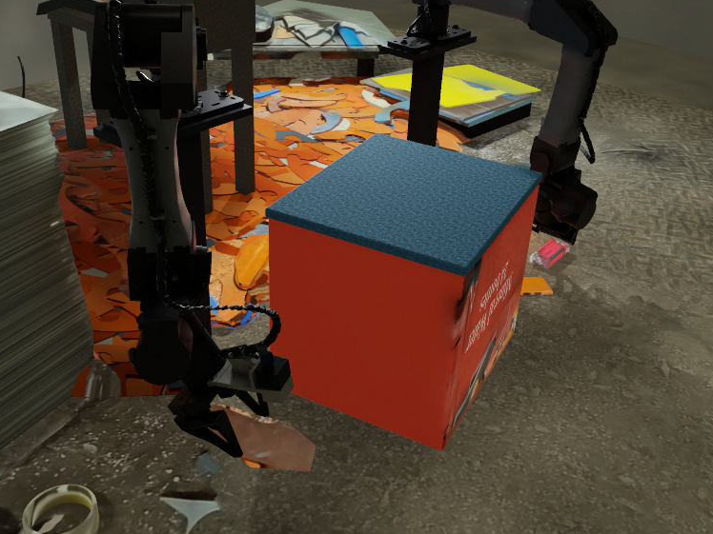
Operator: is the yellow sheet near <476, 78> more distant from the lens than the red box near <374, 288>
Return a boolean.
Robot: true
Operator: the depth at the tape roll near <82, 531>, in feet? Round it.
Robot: 3 ft
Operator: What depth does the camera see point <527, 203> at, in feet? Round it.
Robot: 4 ft
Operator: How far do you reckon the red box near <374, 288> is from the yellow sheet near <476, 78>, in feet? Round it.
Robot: 5 ft
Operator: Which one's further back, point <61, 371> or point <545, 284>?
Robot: point <545, 284>
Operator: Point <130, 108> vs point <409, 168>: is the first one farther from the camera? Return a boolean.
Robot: false
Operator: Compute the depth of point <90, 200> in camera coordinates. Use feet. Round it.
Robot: 5 ft
